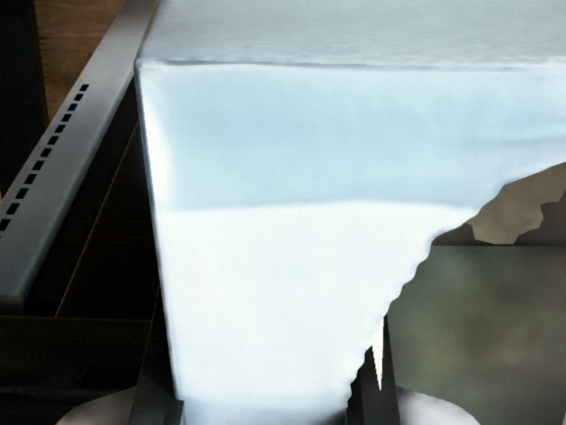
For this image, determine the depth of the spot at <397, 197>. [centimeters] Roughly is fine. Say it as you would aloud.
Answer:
Nine centimetres
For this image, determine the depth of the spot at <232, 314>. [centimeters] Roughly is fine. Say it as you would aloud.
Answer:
Ten centimetres
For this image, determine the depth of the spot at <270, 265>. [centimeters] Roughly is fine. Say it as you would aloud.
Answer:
Ten centimetres
